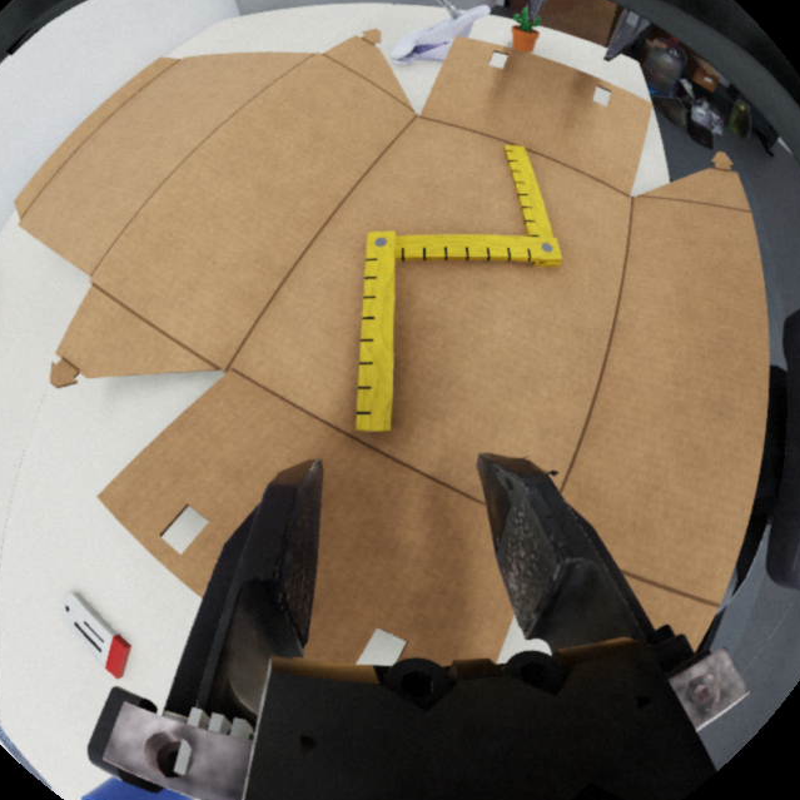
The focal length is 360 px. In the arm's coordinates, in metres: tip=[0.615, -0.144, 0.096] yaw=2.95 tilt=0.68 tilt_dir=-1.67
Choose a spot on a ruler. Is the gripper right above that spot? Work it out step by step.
Ruler: at (368, 396)
Spot straight below the gripper: (405, 470)
Offset right in the picture ≈ -0.017 m
Offset up in the picture ≈ 0.034 m
Picture right, in the arm's axes = (cos(yaw), sin(yaw)) = (cos(2.95), sin(2.95)) = (-0.982, 0.190)
Picture up, in the arm's axes = (-sin(yaw), cos(yaw)) = (-0.190, -0.982)
Move = offset right × picture right + offset up × picture up = -0.017 × (-0.982, 0.190) + 0.034 × (-0.190, -0.982) = (0.010, -0.037) m
New position = tip + move = (0.615, -0.144) + (0.010, -0.037) = (0.625, -0.181) m
Length of the move = √(0.010² + (-0.037)²) = 0.038 m
Lined up (within 0.02 m)? 0.038 ≥ 0.02, so no
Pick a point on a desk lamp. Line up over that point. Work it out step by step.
Desk lamp: at (433, 46)
Spot straight below the gripper: (405, 470)
Offset right in the picture ≈ 0.052 m
Offset up in the picture ≈ 0.401 m
Picture right, in the arm's axes = (cos(yaw), sin(yaw)) = (cos(2.95), sin(2.95)) = (-0.982, 0.190)
Picture up, in the arm's axes = (-sin(yaw), cos(yaw)) = (-0.190, -0.982)
Move = offset right × picture right + offset up × picture up = 0.052 × (-0.982, 0.190) + 0.401 × (-0.190, -0.982) = (-0.127, -0.384) m
New position = tip + move = (0.615, -0.144) + (-0.127, -0.384) = (0.488, -0.528) m
Length of the move = √((-0.127)² + (-0.384)²) = 0.404 m
Lined up before the move (within 0.02 m)? 0.404 ≥ 0.02, so no
